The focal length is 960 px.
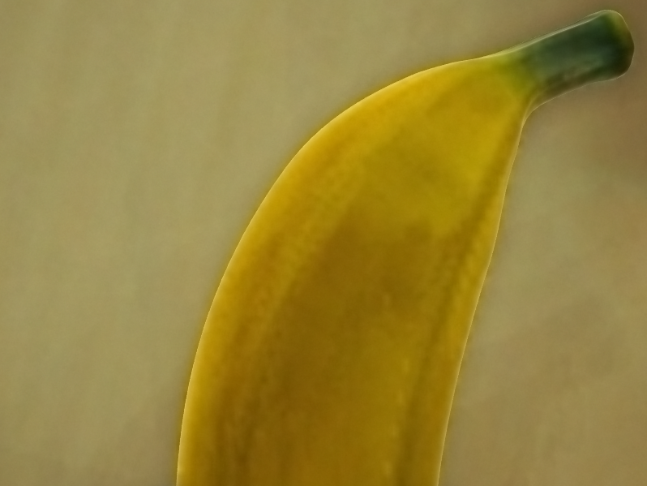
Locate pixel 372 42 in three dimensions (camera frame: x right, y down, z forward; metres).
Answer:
(0.010, -0.041, 0.197)

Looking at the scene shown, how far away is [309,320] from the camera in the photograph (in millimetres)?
120

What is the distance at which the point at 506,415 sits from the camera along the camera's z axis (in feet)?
0.663

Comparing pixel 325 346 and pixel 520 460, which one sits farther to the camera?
pixel 520 460

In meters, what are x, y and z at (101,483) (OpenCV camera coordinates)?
(-0.046, 0.049, 0.197)

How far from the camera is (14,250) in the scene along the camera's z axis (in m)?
0.194

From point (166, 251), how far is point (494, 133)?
0.085m

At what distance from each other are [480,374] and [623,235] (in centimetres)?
4.1

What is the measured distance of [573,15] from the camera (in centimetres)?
19.9

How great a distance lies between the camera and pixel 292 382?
12.0 centimetres

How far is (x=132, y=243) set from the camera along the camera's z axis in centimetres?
19.5

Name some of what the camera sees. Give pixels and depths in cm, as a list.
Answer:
- yellow banana (396, 177): 12.5 cm

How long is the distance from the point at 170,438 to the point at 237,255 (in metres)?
0.076

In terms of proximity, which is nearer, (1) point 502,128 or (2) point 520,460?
(1) point 502,128

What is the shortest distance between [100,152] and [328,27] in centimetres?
5.4

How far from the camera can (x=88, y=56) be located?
19.3cm

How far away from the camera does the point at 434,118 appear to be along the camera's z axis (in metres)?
0.130
